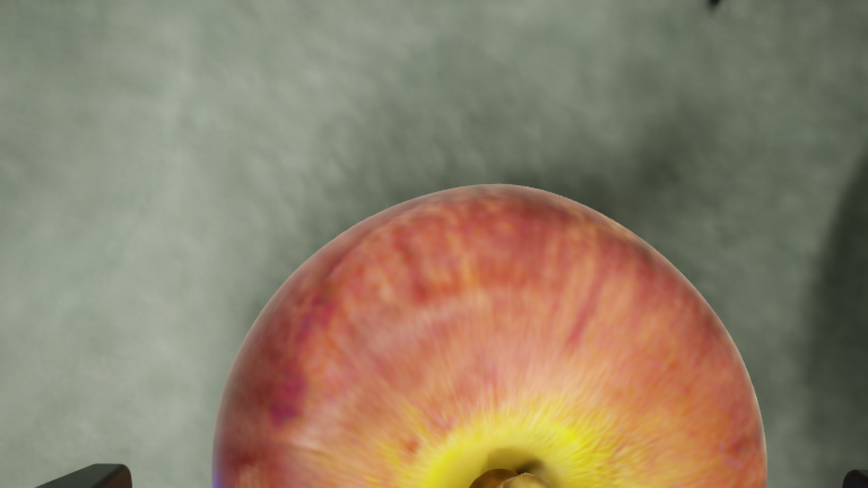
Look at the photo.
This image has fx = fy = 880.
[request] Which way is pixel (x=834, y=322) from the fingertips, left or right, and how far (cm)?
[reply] About 6.6 centimetres right, I think.
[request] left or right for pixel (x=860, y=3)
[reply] Easy: right.
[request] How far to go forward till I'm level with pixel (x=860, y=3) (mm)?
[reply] 69 millimetres along the approach axis.
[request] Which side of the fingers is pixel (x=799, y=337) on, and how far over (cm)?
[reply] Probably 5.9 centimetres right.
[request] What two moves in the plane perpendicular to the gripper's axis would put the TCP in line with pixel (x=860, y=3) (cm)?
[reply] The gripper should go 7.3 centimetres right and 6.5 centimetres up.
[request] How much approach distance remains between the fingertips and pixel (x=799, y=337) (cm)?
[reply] Roughly 5.2 centimetres ahead of the tips.
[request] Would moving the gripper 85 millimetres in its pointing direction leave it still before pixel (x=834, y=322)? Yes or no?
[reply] no
